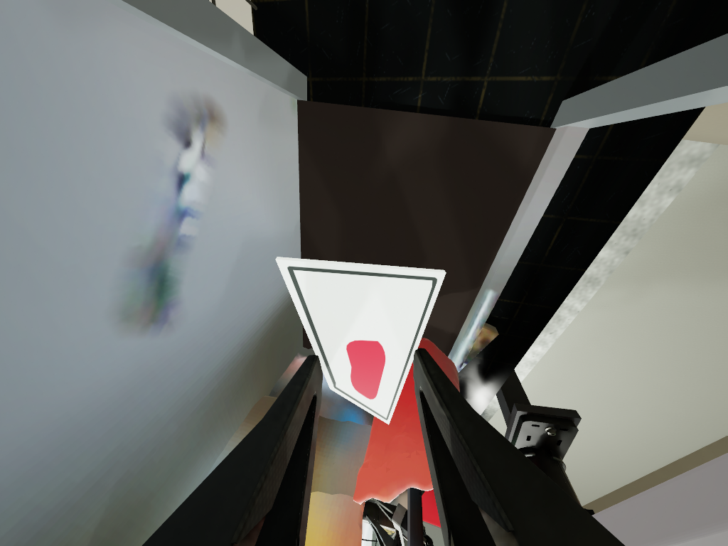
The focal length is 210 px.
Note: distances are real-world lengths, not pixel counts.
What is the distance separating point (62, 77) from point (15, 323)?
0.276 ft

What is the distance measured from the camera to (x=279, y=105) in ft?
0.576

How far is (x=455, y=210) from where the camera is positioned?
212 mm

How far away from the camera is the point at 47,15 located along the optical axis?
6.5 cm

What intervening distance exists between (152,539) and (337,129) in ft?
0.811

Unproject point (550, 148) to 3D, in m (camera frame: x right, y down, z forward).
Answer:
(0.152, -0.101, 0.171)

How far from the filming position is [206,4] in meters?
0.100

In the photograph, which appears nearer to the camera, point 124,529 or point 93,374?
point 93,374

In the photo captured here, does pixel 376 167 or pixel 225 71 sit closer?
pixel 225 71

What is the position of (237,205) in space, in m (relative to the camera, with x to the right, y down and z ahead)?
(-0.093, -0.049, 0.154)

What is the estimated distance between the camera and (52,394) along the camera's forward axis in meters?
0.083

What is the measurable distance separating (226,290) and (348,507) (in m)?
0.227

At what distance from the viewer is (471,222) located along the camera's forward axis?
0.214 meters

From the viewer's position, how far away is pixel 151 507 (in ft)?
0.451

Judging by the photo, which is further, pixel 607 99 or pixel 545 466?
pixel 545 466

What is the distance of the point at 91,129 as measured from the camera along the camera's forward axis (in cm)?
7.8

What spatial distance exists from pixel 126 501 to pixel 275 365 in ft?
0.502

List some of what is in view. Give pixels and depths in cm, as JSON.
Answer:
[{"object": "white card", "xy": [359, 327], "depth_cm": 8.3}]
